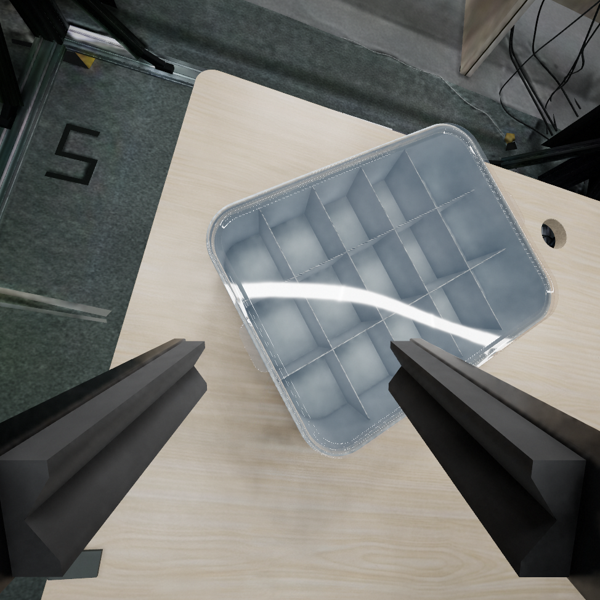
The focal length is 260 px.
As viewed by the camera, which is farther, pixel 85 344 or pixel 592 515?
pixel 85 344

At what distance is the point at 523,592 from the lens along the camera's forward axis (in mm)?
312

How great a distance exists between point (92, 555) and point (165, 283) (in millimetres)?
256

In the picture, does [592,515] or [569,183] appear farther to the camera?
[569,183]

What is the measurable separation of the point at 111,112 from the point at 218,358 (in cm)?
108.1

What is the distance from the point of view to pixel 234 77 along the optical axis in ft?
1.11

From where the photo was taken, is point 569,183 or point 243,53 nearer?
point 243,53

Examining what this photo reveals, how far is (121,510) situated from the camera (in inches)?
9.83

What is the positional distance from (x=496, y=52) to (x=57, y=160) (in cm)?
197.0

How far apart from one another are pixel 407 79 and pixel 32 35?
4.585ft

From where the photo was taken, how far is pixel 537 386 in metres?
0.36

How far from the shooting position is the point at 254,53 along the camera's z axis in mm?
1041

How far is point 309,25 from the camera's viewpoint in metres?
1.11

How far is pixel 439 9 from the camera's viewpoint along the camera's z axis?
4.187 feet

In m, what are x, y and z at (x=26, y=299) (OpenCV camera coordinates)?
(-0.797, -0.001, 0.775)

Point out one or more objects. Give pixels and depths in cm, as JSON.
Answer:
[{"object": "clear plastic lid", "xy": [469, 263], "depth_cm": 26.7}]

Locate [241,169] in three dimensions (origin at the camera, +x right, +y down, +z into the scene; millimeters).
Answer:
(-72, -159, 323)

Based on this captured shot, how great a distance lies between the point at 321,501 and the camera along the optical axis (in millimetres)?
284
